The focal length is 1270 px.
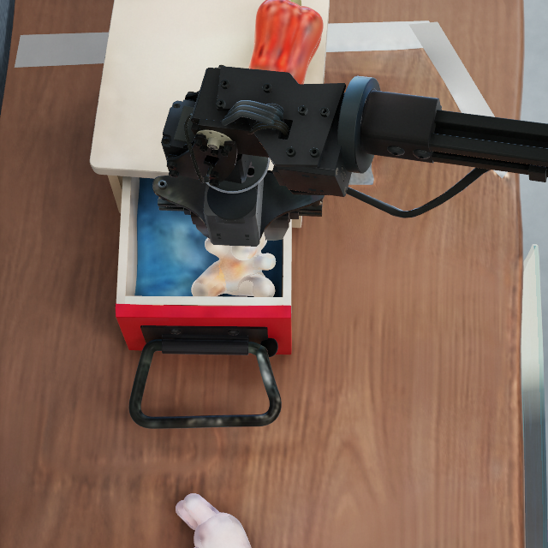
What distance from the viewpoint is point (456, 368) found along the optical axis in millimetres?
901

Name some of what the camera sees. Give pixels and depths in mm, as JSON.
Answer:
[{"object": "drawer", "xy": [271, 322], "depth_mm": 834}]

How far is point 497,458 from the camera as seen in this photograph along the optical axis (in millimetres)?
879

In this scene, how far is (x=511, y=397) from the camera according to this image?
894mm

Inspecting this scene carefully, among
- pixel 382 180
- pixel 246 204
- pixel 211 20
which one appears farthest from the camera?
pixel 382 180

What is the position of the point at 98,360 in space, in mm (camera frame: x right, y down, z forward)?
(-125, 61, 904)

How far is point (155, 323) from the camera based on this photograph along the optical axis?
83.8 centimetres

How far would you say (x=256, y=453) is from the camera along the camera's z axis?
88.2 centimetres

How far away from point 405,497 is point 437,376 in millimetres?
90

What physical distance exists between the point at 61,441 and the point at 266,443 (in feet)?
0.471

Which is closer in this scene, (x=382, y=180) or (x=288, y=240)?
(x=288, y=240)

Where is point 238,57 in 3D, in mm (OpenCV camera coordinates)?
(-24, -148, 869)

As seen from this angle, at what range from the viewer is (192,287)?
853 mm

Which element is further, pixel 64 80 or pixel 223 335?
pixel 64 80

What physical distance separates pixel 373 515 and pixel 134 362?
7.89 inches

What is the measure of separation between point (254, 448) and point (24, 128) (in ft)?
0.996

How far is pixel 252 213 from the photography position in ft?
2.337

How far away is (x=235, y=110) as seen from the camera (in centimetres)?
63.4
